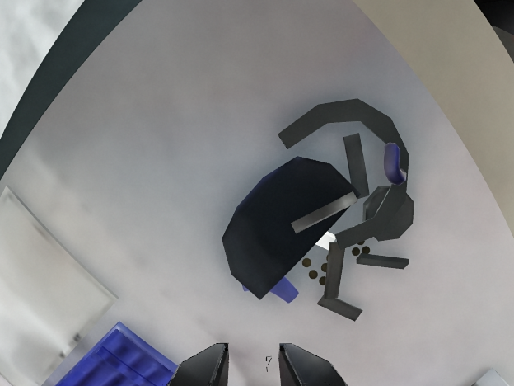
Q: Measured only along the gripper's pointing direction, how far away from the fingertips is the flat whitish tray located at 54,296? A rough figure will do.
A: Something like 5 centimetres.
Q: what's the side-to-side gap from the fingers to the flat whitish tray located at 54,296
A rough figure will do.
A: 9 centimetres left to line up with the flat whitish tray located at 54,296.
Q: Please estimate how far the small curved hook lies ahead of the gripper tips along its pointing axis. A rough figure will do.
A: 3 centimetres along the approach axis.
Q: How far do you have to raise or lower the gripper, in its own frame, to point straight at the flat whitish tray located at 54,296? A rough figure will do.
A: The up/down move of the end effector in its own frame that lines it up with the flat whitish tray located at 54,296 is 2 centimetres down.
